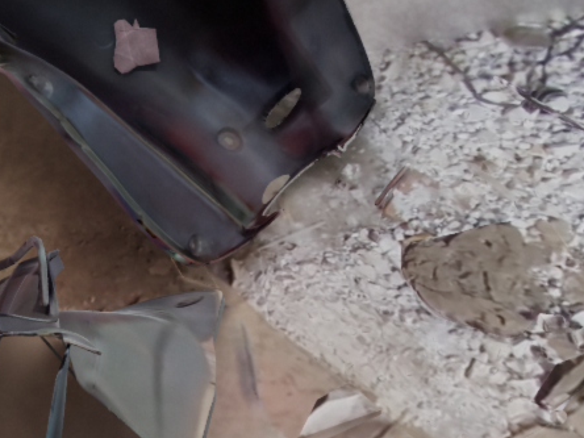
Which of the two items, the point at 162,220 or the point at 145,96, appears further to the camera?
the point at 145,96

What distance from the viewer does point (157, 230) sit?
1913 millimetres

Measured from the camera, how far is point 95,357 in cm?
173.8

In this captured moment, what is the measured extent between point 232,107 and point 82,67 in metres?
0.183

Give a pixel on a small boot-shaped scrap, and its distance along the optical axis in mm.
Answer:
(134, 53), 2086 mm

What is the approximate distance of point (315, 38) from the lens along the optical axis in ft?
6.675

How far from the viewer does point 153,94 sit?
81.87 inches

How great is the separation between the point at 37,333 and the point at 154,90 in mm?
504

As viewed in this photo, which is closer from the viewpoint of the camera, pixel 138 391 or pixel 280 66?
pixel 138 391

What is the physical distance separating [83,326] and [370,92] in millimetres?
499

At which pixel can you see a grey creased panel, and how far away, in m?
(134, 384), 1.743 m

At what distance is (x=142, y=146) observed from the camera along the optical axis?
1.922 metres

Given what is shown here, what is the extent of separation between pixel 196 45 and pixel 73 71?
150 millimetres

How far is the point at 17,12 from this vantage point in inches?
83.99

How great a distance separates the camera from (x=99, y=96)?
2.041 meters

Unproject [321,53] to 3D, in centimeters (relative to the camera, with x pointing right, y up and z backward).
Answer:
(3.4, 19.2, -204.0)

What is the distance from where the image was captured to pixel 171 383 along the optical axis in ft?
5.813

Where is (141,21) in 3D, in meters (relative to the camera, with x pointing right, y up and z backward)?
(-0.181, 0.237, -2.114)
